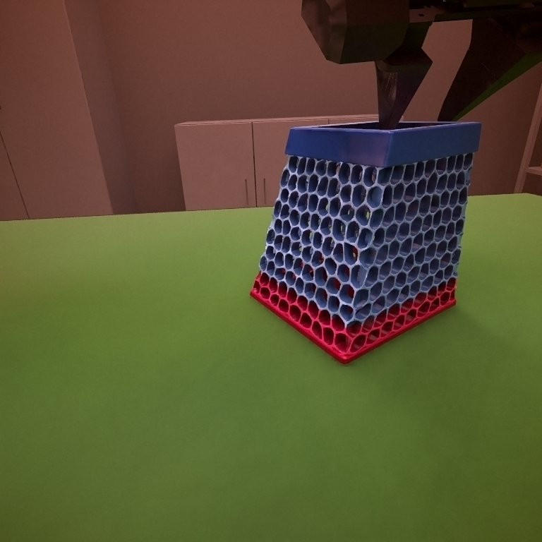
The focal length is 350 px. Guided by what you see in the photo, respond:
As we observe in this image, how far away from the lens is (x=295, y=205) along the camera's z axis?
0.274 metres

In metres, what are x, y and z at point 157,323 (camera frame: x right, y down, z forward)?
(-0.096, 0.045, 0.298)

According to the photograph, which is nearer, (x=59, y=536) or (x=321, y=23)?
(x=59, y=536)

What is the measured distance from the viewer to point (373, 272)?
23.1 cm

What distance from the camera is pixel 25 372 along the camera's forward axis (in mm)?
247

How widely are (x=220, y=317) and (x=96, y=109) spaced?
6.408 feet

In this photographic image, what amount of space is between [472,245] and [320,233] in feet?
0.897

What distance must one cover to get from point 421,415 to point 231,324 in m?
0.155

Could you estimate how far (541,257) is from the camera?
39.3 centimetres

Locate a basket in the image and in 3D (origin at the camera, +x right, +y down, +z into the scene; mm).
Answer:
(387, 265), at (78, -4, 235)

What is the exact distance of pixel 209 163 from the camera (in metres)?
1.875

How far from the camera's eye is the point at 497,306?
30.3 cm

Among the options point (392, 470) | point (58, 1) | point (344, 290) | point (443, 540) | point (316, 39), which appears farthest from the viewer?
point (58, 1)

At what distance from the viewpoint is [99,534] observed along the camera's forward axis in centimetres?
15.0

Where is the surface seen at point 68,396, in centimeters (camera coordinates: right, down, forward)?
(-13.0, 8.0, 22.5)

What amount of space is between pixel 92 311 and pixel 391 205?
27.0 cm

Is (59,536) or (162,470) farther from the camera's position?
(162,470)

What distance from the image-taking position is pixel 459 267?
1.233ft
